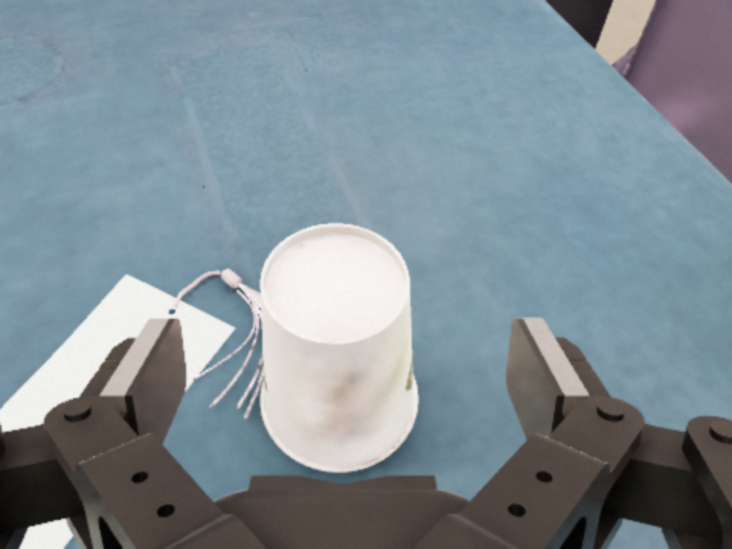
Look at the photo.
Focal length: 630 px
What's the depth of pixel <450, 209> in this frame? about 37.1 cm
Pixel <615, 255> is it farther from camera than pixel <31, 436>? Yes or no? yes
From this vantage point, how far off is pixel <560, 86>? about 44.5 cm
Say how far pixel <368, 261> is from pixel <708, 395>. about 18.7 cm
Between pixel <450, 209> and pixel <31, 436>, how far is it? about 28.5 cm
